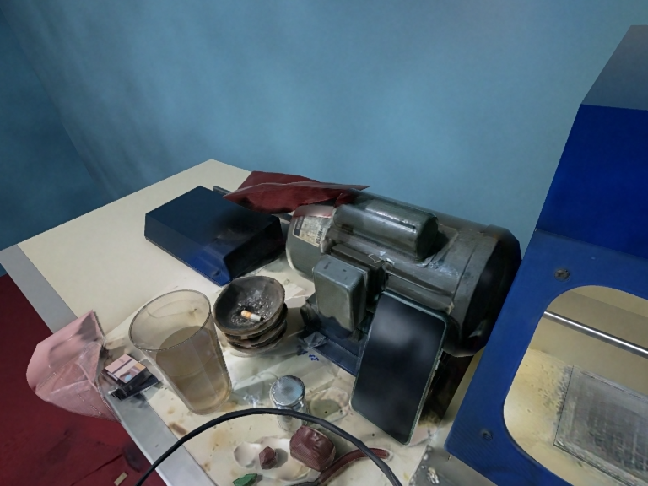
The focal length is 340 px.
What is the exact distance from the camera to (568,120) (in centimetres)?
52.3

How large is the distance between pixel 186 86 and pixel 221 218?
0.656 m

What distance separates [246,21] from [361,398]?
86.5cm

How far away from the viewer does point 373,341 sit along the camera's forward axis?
1.297 feet

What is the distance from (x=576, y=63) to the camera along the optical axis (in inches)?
19.02

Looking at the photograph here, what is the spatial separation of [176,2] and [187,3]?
0.051 metres

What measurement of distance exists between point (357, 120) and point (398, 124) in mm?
104

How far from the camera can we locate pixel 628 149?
0.171 metres

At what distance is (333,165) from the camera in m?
0.882

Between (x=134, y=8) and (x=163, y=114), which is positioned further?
(x=163, y=114)

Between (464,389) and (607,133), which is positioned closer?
(607,133)

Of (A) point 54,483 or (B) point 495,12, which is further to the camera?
(A) point 54,483

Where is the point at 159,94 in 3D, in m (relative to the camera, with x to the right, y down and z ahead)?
(-0.606, -0.550, 1.244)

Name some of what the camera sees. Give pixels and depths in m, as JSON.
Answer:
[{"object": "phone", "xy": [409, 333], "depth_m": 0.366}, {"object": "dark red cloth", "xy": [278, 201], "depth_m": 0.507}, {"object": "tall translucent cup", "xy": [159, 326], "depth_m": 0.412}, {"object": "ashtray bowl", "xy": [245, 293], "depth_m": 0.524}, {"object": "cigarette pack", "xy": [117, 371], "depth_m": 0.476}, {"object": "pink plastic bag", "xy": [63, 380], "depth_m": 0.468}]

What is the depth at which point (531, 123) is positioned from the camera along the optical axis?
1.821 feet

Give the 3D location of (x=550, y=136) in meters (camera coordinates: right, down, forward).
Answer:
(0.368, -0.174, 0.548)

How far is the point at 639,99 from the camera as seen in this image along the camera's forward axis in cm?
17.2

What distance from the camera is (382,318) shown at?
0.383 m
